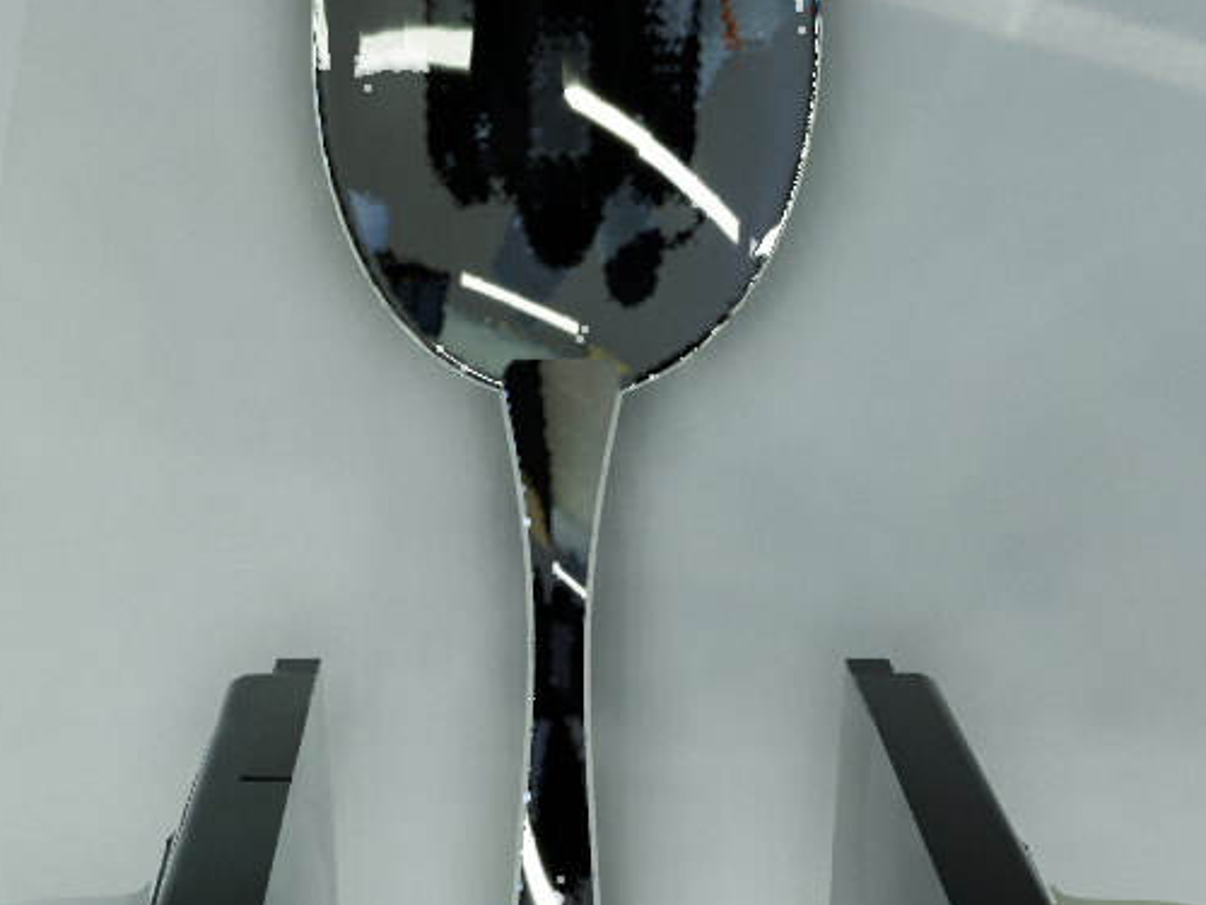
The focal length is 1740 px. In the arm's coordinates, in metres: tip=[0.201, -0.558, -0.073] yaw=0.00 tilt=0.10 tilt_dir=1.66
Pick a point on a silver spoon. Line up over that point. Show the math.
Silver spoon: pixel (582, 244)
Where the gripper would land: (584, 733)
Gap right in the image ~ -0.001 m
Gap up in the image ~ 0.037 m
Image right, in the arm's axes = (cos(yaw), sin(yaw)) = (cos(0.00), sin(0.00)) = (1.000, 0.000)
Image up, in the arm's axes = (-sin(yaw), cos(yaw)) = (0.000, 1.000)
Move = gap right * image right + gap up * image up = -0.001 * (1.000, 0.000) + 0.037 * (0.000, 1.000) = (-0.001, 0.037) m
Target = tip + move = (0.201, -0.558) + (-0.001, 0.037) = (0.200, -0.521) m
Length of the move = sqrt((-0.001)**2 + 0.037**2) = 0.037 m
Lined up to begin with (within 0.02 m)? 0.037 >= 0.02, so no
